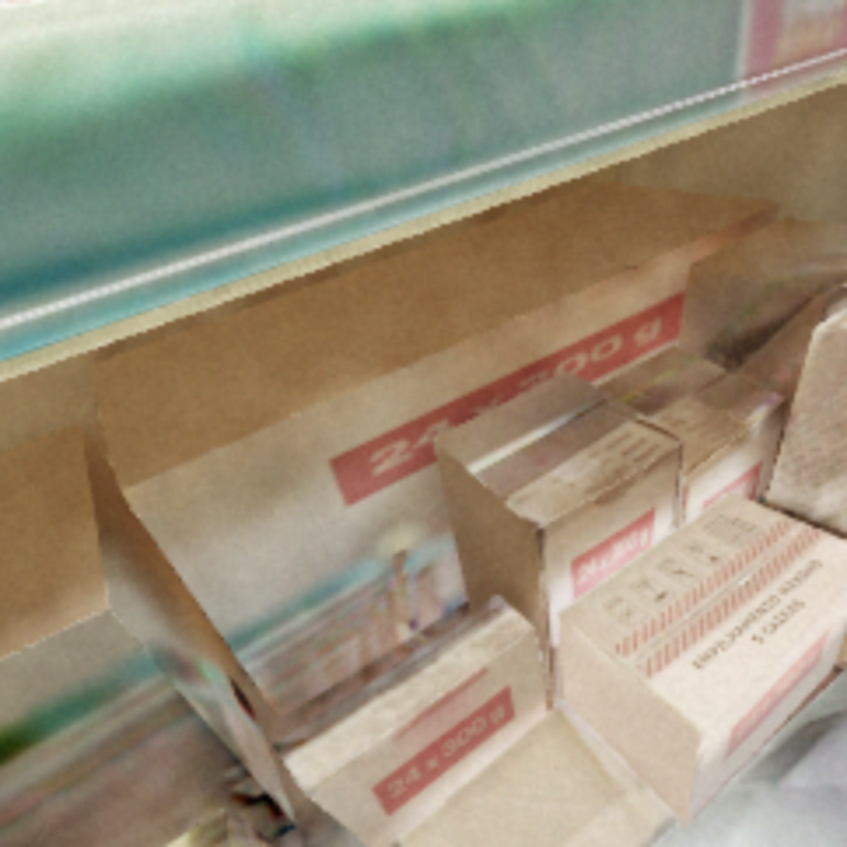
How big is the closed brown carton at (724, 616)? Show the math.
Actual size: about 36.1 cm
Opposite edges: (602, 739), (813, 528)
Size in pixels = sqrt((813 - 602)^2 + (739 - 528)^2) = 298 px
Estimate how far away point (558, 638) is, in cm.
68.0
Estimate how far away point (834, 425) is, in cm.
59.7
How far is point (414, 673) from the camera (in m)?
0.622
